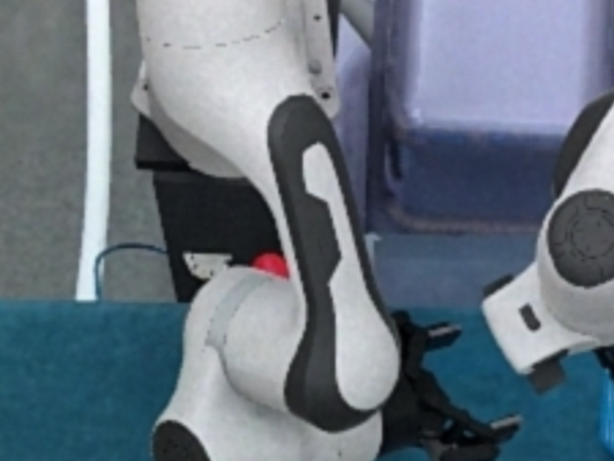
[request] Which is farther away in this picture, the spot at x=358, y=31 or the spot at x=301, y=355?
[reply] the spot at x=358, y=31
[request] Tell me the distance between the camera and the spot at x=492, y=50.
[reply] 3.61 m
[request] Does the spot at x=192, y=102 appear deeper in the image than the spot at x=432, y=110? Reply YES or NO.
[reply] NO
